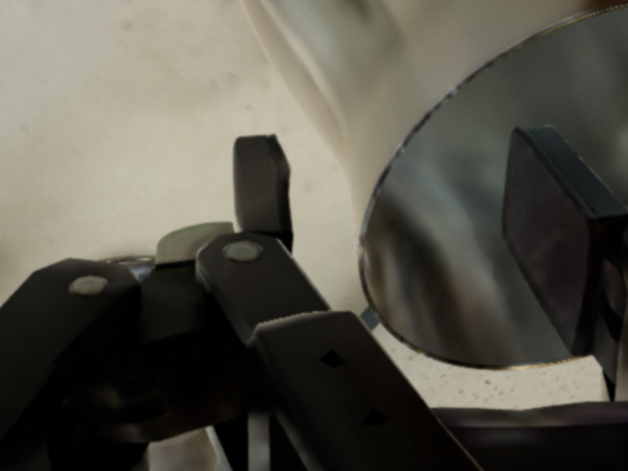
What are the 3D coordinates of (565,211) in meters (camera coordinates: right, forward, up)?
(0.035, 0.141, 0.003)

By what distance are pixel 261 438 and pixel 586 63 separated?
0.516 feet

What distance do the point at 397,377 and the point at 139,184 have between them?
0.875 feet

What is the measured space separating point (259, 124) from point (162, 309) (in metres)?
0.23

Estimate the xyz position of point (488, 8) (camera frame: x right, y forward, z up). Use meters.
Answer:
(0.027, 0.152, 0.035)

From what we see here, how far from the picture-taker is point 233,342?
108 millimetres

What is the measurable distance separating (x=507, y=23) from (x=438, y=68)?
12mm

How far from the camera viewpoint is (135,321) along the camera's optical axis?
113mm

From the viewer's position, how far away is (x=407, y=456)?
8.2 cm

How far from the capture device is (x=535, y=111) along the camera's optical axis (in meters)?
0.24

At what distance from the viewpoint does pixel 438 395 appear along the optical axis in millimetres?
480

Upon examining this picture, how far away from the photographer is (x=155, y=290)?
122mm

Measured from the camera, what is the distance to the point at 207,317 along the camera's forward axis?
118 millimetres

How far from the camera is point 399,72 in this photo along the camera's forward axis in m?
0.16

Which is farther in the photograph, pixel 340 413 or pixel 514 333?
pixel 514 333

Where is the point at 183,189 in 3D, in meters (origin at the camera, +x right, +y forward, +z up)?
(-0.047, 0.353, 0.017)

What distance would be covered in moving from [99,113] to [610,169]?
0.18m

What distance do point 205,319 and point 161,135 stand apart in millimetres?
225

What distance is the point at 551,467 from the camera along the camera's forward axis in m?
0.09
